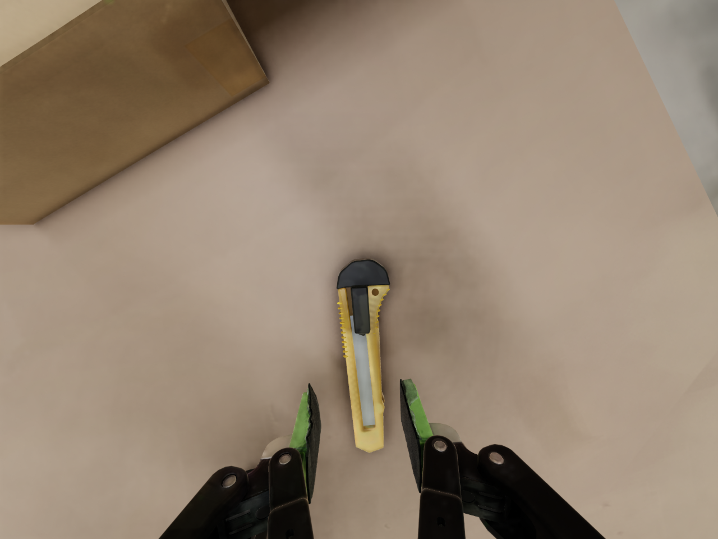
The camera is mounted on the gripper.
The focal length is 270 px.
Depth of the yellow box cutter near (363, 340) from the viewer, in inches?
7.6 in
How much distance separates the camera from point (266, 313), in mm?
197 mm
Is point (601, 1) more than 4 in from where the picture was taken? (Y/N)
Y
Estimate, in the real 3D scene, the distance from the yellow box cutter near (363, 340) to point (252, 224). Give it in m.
0.111 m
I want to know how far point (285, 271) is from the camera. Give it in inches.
7.6 in
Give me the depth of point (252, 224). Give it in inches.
7.3 in
